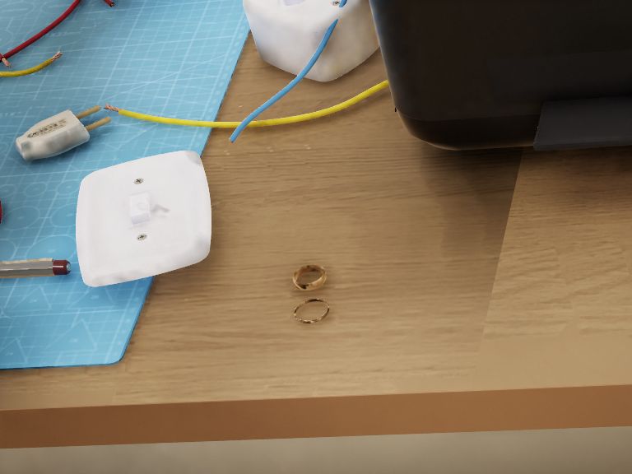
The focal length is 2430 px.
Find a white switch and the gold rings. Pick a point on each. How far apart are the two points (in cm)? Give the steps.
White switch: pixel (126, 197), depth: about 150.0 cm
Gold rings: pixel (309, 286), depth: about 142.6 cm
Gap in the image plane: about 12.6 cm
Depth gap = 150.0 - 142.6 = 7.4 cm
Distance = sqrt(gap in the image plane^2 + depth gap^2) = sqrt(12.6^2 + 7.4^2) = 14.6 cm
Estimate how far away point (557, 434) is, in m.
2.16
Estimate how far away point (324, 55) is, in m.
1.60
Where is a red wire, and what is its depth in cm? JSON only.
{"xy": [36, 36], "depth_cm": 173.9}
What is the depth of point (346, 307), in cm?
140.8
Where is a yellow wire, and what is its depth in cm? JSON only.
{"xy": [48, 60], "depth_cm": 170.6}
